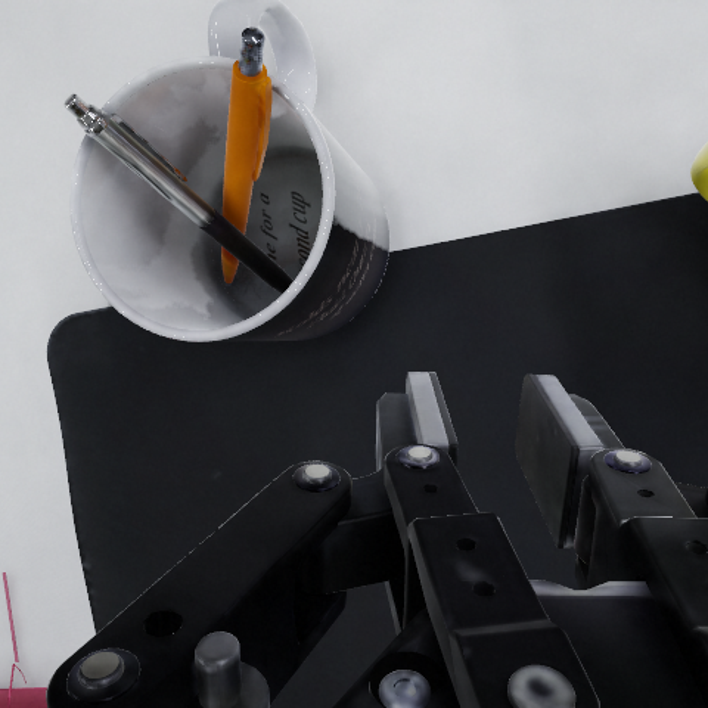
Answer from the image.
<question>The gripper tips — how far from the silver black pen seen at x=124, y=139, in mm?</question>
<answer>141</answer>
<question>What's the sideways correction so the jaws line up with the orange pen seen at x=238, y=176, in mm?</question>
<answer>66 to the left</answer>
<question>Moving forward 190 mm along where it's aimed, does the hand stay short of the orange pen seen at x=238, y=176?</question>
<answer>no</answer>
<question>What movement along the gripper's own three axes takes its tips to the point at x=621, y=127, in mm?</question>
<answer>80 to the right, 50 up and 149 forward</answer>
<question>Which direction, left or right, aligns the end effector with the point at x=696, y=325?</question>
<answer>right</answer>
<question>From the camera's perspective on the wrist, up or down to point at the orange pen seen at x=238, y=176?</question>
<answer>up</answer>
